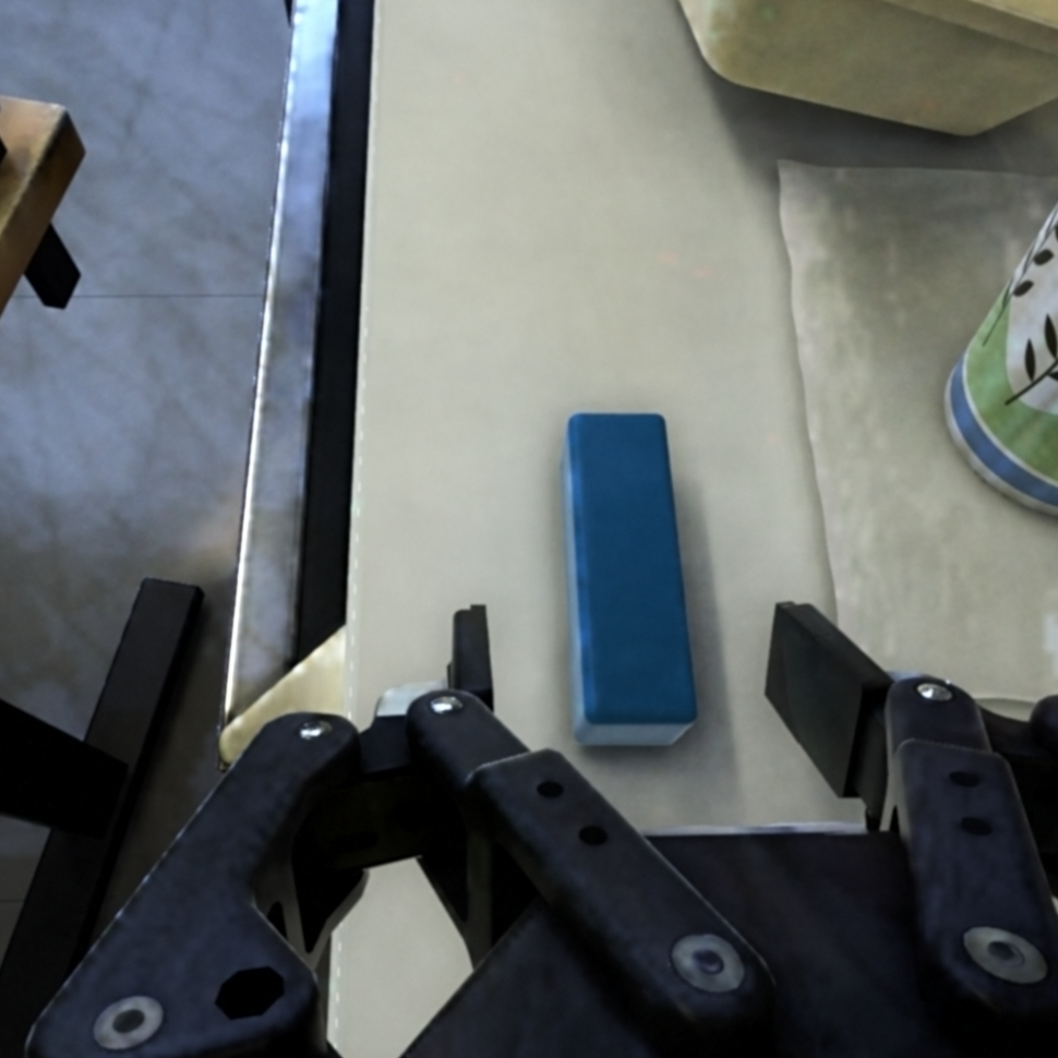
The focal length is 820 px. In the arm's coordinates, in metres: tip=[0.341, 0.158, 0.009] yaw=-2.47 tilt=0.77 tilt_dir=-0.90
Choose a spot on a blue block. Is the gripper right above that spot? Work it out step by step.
Blue block: at (606, 484)
Where the gripper would land: (619, 650)
Error right in the picture ≈ 0.000 m
Error up in the picture ≈ 0.041 m
Picture right, in the arm's axes = (cos(yaw), sin(yaw)) = (cos(-2.47), sin(-2.47)) = (-0.783, -0.622)
Picture up, in the arm's axes = (-sin(yaw), cos(yaw)) = (0.622, -0.783)
Move = error right · picture right + error up · picture up = 0.000 · (-0.783, -0.622) + 0.041 · (0.622, -0.783) = (0.026, -0.032) m
New position = tip + move = (0.341, 0.158) + (0.026, -0.032) = (0.367, 0.126) m
Distance to move = √(0.026² + (-0.032)²) = 0.041 m
Lined up (within 0.02 m)? 0.041 ≥ 0.02, so no
